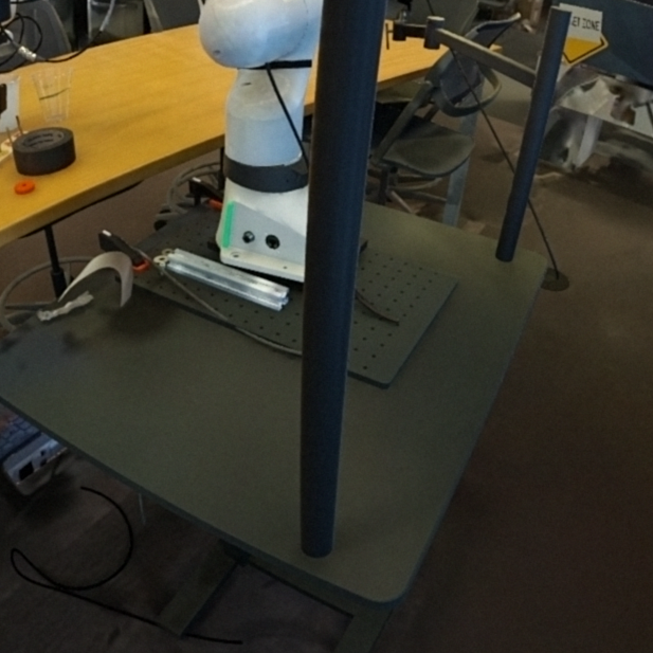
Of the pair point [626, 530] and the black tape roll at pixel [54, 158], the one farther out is point [626, 530].
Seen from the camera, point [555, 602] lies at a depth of 144 centimeters.
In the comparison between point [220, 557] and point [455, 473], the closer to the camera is point [455, 473].
